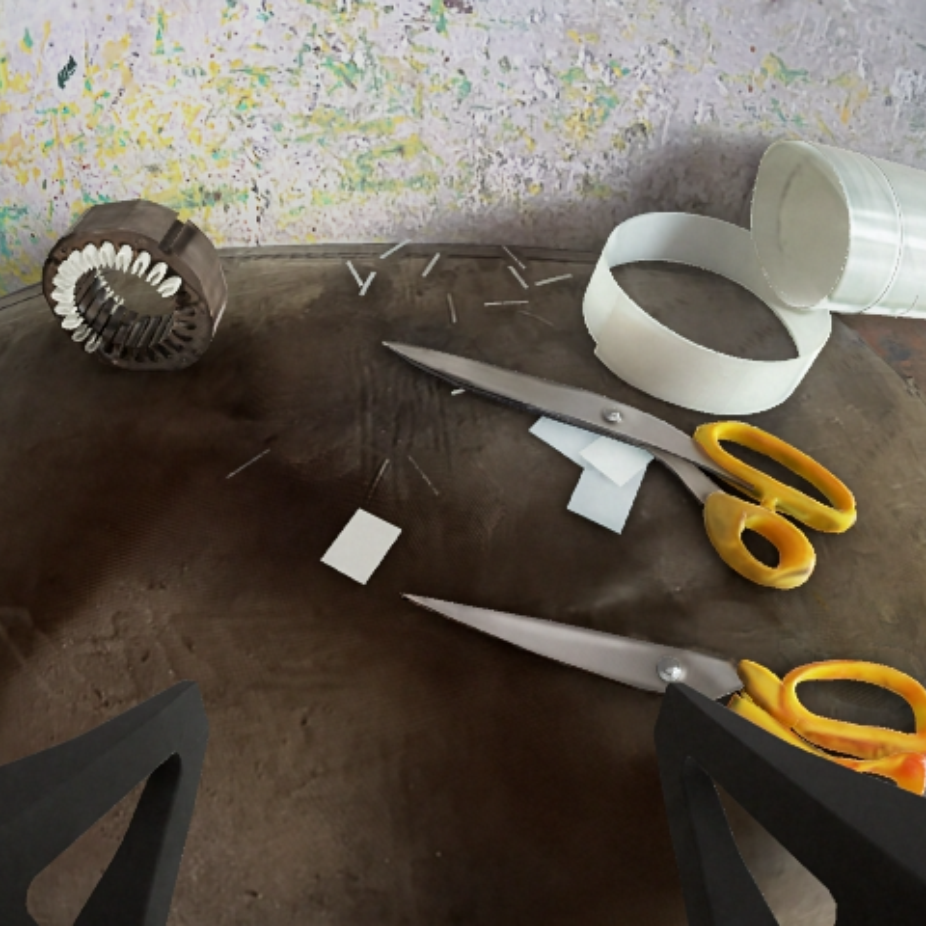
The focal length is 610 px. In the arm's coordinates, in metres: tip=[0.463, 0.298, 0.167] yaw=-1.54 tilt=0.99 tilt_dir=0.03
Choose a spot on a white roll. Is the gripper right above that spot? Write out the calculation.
White roll: pixel (818, 199)
Spot straight below the gripper: (431, 786)
Offset right in the picture ≈ 0.276 m
Offset up in the picture ≈ 0.346 m
Picture right, in the arm's axes = (cos(yaw), sin(yaw)) = (cos(-1.54), sin(-1.54)) = (0.031, -1.000)
Picture up, in the arm's axes = (-sin(yaw), cos(yaw)) = (1.000, 0.031)
Move = offset right × picture right + offset up × picture up = 0.276 × (0.031, -1.000) + 0.346 × (1.000, 0.031) = (0.355, -0.265) m
Goal = tip + move = (0.463, 0.298) + (0.355, -0.265) = (0.818, 0.033) m
Length of the move = √(0.355² + (-0.265)²) = 0.443 m
Lined up (within 0.02 m)? 0.443 ≥ 0.02, so no
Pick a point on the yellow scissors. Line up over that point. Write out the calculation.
Yellow scissors: pixel (573, 409)
Spot straight below the gripper: (431, 786)
Offset right in the picture ≈ 0.067 m
Offset up in the picture ≈ 0.172 m
Picture right, in the arm's axes = (cos(yaw), sin(yaw)) = (cos(-1.54), sin(-1.54)) = (0.031, -1.000)
Picture up, in the arm's axes = (-sin(yaw), cos(yaw)) = (1.000, 0.031)
Move = offset right × picture right + offset up × picture up = 0.067 × (0.031, -1.000) + 0.172 × (1.000, 0.031) = (0.174, -0.062) m
Goal = tip + move = (0.463, 0.298) + (0.174, -0.062) = (0.637, 0.236) m
Length of the move = √(0.174² + (-0.062)²) = 0.185 m
Lined up already (within 0.02 m)? 0.185 ≥ 0.02, so no
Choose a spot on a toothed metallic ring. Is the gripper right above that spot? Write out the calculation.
Toothed metallic ring: pixel (195, 265)
Spot straight below the gripper: (431, 786)
Offset right in the picture ≈ -0.118 m
Offset up in the picture ≈ 0.210 m
Picture right, in the arm's axes = (cos(yaw), sin(yaw)) = (cos(-1.54), sin(-1.54)) = (0.031, -1.000)
Picture up, in the arm's axes = (-sin(yaw), cos(yaw)) = (1.000, 0.031)
Move = offset right × picture right + offset up × picture up = -0.118 × (0.031, -1.000) + 0.210 × (1.000, 0.031) = (0.206, 0.125) m
Goal = tip + move = (0.463, 0.298) + (0.206, 0.125) = (0.669, 0.423) m
Length of the move = √(0.206² + 0.125²) = 0.241 m
Lined up (within 0.02 m)? 0.241 ≥ 0.02, so no
